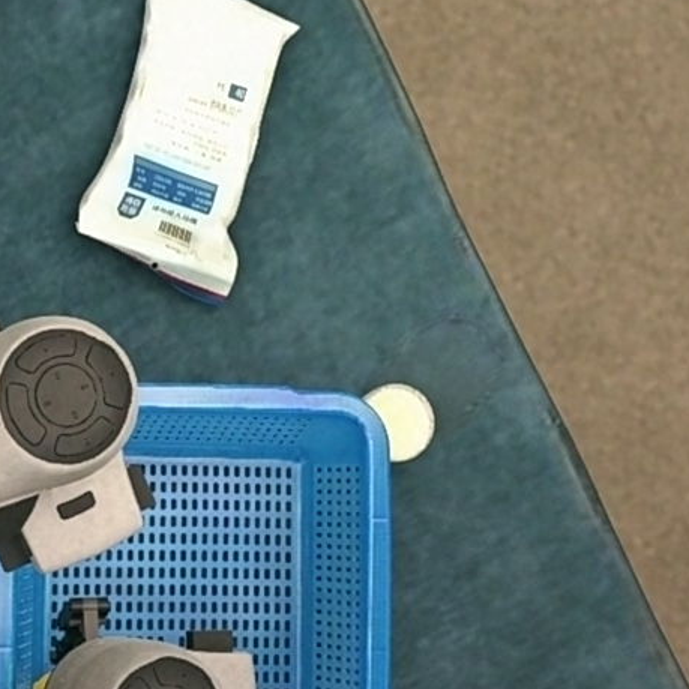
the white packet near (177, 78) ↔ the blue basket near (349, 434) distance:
0.28 meters
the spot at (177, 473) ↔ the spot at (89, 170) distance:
0.22 meters
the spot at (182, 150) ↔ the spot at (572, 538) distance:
0.39 meters
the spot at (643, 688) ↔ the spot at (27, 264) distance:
0.53 meters
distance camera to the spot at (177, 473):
2.28 meters
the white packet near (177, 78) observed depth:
2.28 meters
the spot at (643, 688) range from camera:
2.34 meters
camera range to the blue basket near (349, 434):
2.23 meters
